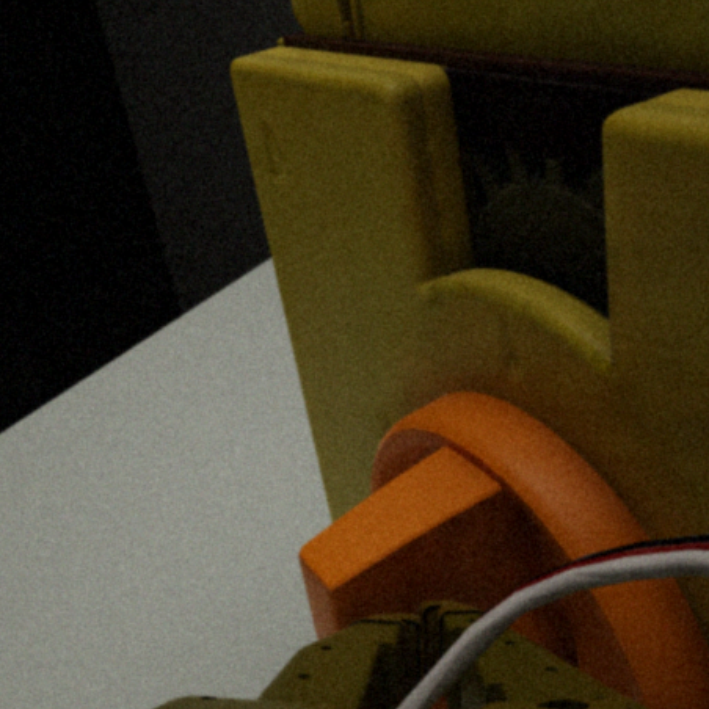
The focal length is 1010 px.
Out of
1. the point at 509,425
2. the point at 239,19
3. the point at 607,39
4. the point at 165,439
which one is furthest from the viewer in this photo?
the point at 239,19

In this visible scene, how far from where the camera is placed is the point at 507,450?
0.544 ft

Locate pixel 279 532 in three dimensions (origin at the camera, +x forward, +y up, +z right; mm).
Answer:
(532, -95, -40)

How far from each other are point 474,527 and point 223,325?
2.112ft

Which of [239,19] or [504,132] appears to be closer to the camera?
[504,132]

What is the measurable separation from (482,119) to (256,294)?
0.674 meters

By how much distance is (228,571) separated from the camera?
51.0 cm

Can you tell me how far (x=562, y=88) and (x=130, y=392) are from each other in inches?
23.44

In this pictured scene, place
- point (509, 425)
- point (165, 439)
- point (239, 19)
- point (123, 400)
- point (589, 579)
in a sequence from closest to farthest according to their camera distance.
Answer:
point (589, 579), point (509, 425), point (165, 439), point (123, 400), point (239, 19)

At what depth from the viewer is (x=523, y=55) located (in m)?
0.167

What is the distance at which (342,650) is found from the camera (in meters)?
0.135

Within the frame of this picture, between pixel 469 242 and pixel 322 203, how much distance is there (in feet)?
0.122

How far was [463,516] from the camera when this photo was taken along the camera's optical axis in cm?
16.3

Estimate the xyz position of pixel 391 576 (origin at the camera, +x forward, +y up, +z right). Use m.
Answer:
(0.161, -0.035, 0.006)

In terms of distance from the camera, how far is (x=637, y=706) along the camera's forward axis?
0.380 feet

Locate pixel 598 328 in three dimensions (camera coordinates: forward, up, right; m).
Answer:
(0.154, 0.004, 0.037)

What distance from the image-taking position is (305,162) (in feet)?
0.701

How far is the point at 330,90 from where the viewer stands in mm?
192

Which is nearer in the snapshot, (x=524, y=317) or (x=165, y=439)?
(x=524, y=317)

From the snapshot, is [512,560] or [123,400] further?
[123,400]

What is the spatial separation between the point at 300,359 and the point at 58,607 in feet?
1.012

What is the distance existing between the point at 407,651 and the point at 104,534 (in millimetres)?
441

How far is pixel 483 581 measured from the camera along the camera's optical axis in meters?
0.171
